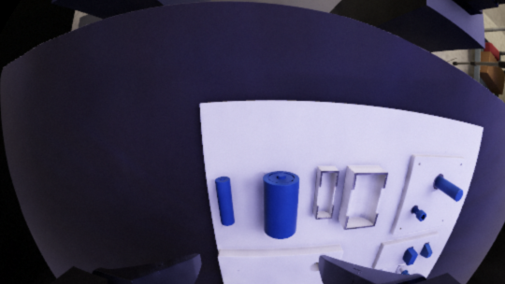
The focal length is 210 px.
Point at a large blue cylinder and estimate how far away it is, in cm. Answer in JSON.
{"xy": [278, 214], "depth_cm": 18.1}
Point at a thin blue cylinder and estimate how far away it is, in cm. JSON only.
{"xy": [224, 193], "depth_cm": 19.2}
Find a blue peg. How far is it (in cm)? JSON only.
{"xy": [454, 194], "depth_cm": 16.9}
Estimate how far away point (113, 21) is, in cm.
13.5
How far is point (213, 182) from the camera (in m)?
0.20
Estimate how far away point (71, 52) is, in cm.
13.9
